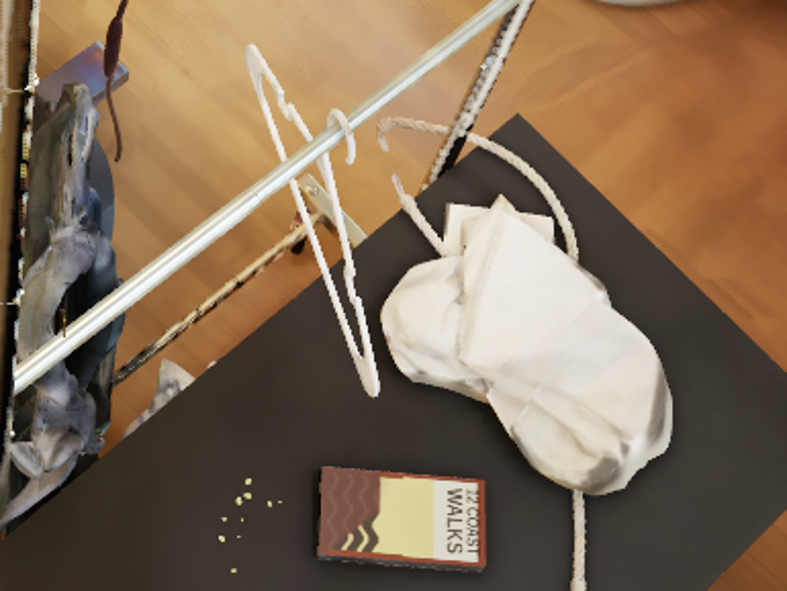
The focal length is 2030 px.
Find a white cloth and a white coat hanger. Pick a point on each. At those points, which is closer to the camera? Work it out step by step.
White cloth: pixel (577, 397), depth ~ 227.3 cm
White coat hanger: pixel (323, 162), depth ~ 204.1 cm
Compare the depths: 204.1 < 227.3
Answer: white coat hanger
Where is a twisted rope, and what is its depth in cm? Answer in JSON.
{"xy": [579, 569], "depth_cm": 224.1}
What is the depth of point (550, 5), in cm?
309.1
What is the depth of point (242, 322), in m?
2.812
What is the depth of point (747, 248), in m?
2.966
